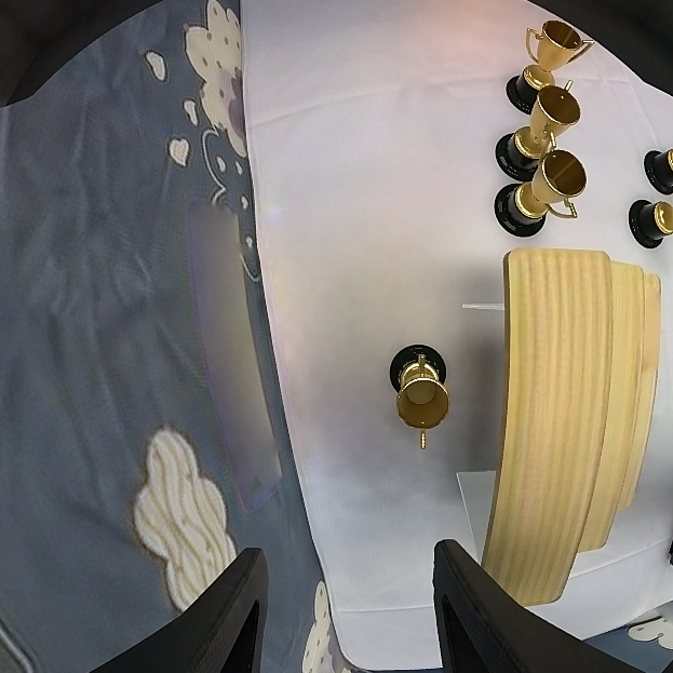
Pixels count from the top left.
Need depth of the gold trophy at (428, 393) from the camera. About 0.235 m.
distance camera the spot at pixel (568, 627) About 0.276 m.
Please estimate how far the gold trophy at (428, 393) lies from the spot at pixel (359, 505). About 0.149 m.
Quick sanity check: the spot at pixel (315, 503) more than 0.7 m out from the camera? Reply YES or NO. NO.
